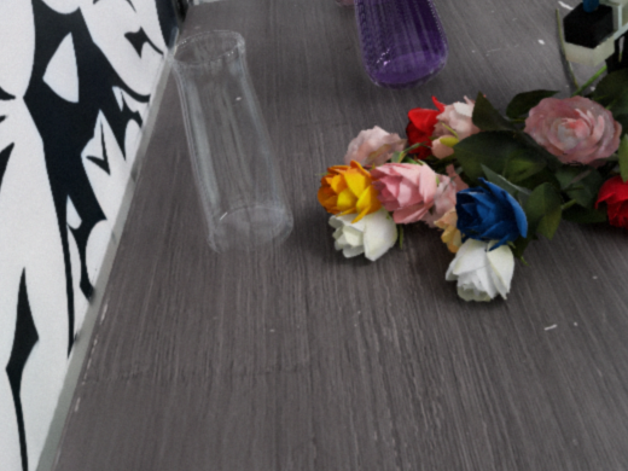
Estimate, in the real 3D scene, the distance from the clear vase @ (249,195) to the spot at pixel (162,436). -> 22.3 cm.
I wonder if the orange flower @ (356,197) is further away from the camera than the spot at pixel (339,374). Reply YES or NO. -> YES.
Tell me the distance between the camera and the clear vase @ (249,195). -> 64.5 cm.
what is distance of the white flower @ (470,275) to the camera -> 59.3 cm.
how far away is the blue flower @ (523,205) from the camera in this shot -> 60.8 cm.
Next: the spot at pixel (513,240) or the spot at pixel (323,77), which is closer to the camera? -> The spot at pixel (513,240).
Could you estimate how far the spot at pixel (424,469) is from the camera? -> 48.9 cm.
